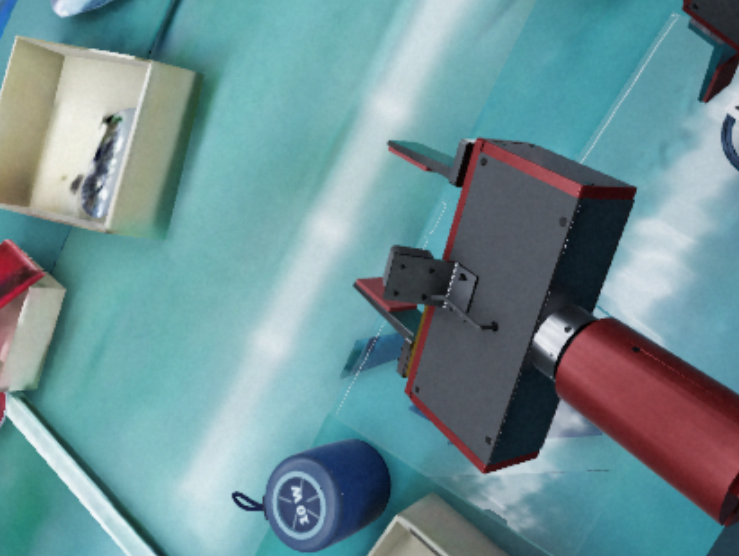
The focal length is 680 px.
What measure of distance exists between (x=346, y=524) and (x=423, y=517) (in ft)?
0.20

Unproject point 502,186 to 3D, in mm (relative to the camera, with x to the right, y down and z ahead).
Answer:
(67, -48, 334)

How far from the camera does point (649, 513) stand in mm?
508

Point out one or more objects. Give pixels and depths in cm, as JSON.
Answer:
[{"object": "open cardboard box", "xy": [101, 139], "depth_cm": 80.4}]

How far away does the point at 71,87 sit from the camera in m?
0.85

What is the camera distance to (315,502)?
0.54 metres

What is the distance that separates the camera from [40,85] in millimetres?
839

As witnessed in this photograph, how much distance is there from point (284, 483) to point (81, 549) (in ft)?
1.15

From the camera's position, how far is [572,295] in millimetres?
329

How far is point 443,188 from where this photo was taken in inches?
23.55

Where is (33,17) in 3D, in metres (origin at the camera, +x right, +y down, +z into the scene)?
(-0.458, -0.360, 0.903)

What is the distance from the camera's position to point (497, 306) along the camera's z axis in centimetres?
34.3

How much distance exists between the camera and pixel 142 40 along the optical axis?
796 millimetres
